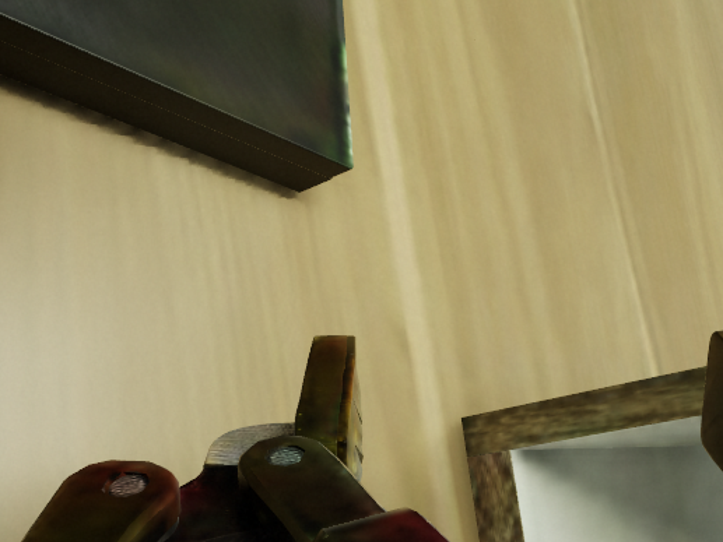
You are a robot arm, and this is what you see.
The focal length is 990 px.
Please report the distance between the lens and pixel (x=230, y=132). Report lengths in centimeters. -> Around 24.2cm.
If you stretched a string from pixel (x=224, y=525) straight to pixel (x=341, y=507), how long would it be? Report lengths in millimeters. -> roughly 16mm
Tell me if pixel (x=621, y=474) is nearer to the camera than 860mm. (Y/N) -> Y
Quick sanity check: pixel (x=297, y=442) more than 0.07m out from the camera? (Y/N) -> Y
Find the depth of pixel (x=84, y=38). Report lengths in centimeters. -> That's 20.6cm.
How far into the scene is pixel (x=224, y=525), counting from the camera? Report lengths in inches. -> Roughly 4.6in from the viewpoint.
